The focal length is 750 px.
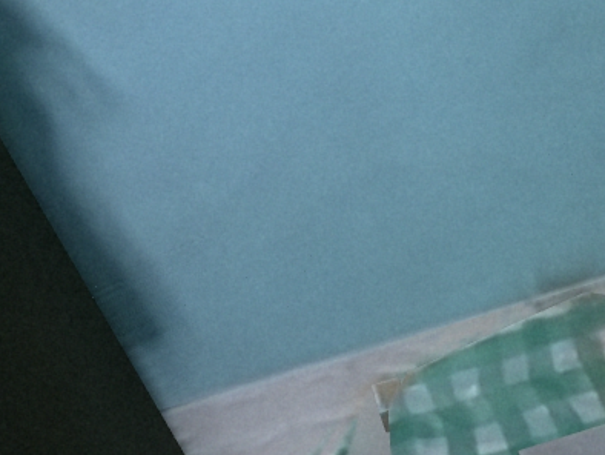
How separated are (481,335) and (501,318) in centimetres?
3.4

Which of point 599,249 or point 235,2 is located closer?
point 235,2

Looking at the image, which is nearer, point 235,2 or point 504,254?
point 235,2

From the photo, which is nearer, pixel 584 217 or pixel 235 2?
pixel 235 2

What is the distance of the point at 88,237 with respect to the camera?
841mm

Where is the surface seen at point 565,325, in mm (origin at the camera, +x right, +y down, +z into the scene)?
(320, 118, 921)

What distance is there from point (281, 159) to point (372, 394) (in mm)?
369

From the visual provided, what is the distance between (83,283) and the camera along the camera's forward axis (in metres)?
0.86

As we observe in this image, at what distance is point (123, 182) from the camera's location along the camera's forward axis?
0.81 m

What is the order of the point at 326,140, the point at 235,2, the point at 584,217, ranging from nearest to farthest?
the point at 235,2 → the point at 326,140 → the point at 584,217

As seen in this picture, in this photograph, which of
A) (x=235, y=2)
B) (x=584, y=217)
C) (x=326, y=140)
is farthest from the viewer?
(x=584, y=217)

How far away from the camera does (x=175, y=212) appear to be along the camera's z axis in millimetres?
838

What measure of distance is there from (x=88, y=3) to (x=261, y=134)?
21.8cm

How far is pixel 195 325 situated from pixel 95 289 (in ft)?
0.41

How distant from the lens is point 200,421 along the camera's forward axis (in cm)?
99.8

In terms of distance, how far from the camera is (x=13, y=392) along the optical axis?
2.071 feet

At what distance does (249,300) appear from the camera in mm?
909

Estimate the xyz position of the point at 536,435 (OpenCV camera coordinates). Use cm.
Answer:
(26.5, 23.5, 86.2)

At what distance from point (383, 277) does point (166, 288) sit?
259mm

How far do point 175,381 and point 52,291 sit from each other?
0.804ft

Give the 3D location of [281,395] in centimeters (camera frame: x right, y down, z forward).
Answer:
(-2.7, 21.9, 99.2)

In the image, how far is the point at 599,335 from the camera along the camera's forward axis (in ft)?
3.00

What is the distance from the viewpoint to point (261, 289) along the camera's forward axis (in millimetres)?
903
